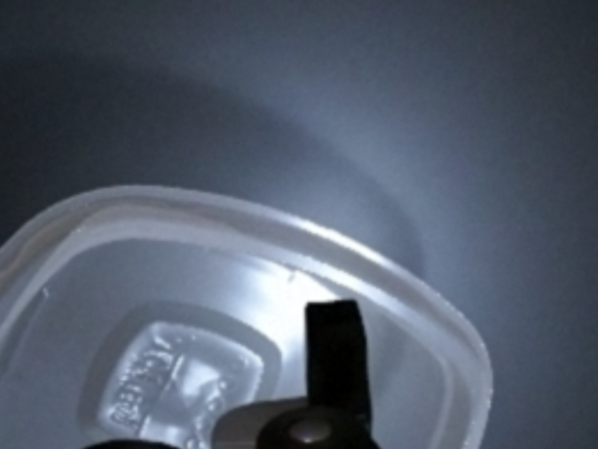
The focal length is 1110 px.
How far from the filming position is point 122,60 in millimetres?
347

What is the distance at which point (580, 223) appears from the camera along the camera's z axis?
40.3cm

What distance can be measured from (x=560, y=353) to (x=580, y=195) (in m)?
0.07

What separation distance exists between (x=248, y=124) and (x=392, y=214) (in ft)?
0.20

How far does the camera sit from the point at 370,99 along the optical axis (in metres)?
0.37

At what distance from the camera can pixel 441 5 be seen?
1.178 ft

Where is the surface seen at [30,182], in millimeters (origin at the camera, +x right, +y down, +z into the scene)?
(-84, -13, 357)

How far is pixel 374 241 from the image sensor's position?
0.39 m

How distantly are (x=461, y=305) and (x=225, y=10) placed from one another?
0.460 feet

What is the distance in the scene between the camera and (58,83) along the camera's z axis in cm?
34.6

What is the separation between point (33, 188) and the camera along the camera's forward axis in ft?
1.17

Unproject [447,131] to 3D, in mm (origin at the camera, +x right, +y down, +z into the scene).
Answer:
(51, -32, 377)

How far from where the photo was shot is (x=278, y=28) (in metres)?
0.35

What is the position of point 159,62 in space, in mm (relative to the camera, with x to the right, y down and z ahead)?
(-43, -50, 349)

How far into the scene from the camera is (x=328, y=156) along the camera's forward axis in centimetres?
37.3

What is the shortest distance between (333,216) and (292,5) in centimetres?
7.4
